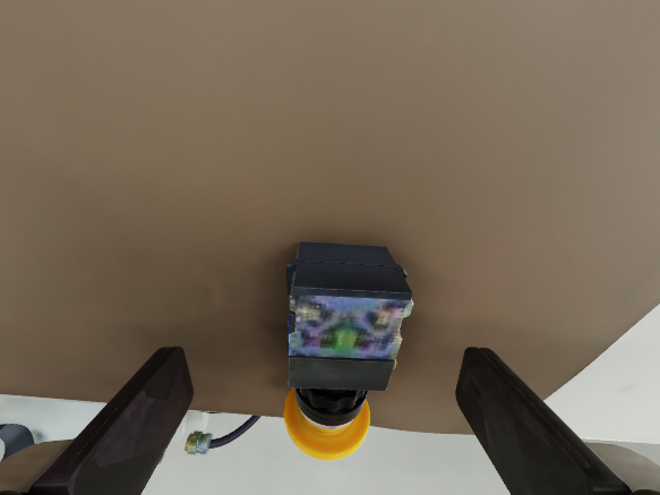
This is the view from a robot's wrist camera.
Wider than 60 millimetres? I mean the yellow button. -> no
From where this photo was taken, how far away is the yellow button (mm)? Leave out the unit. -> 89
